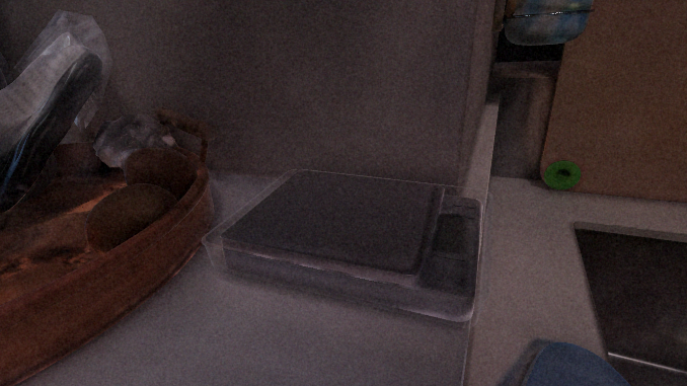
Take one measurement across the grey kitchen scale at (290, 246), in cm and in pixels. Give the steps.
True size ≈ 14.6 cm
Edges: (243, 204), (492, 263)
Apparent size = √((492 − 243)² + (263 − 204)²) = 256 px
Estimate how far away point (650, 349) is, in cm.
51.1
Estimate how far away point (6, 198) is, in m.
0.224
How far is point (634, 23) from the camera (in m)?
0.462
